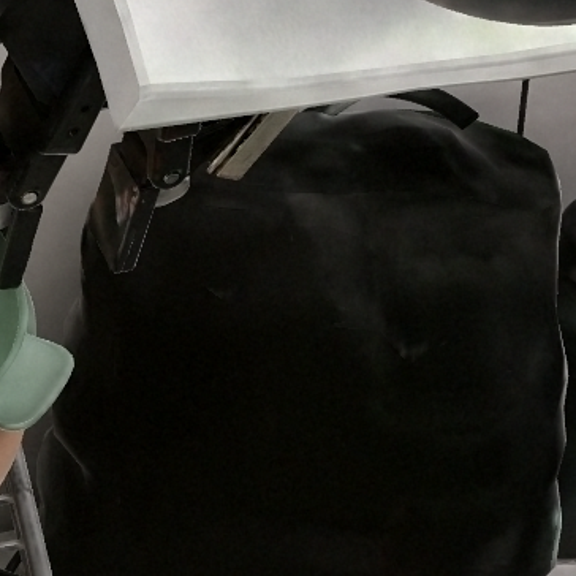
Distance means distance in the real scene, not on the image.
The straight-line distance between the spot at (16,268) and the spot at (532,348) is 0.77 meters.
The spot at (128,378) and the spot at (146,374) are 0.01 meters apart.
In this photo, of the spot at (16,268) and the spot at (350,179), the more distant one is the spot at (350,179).
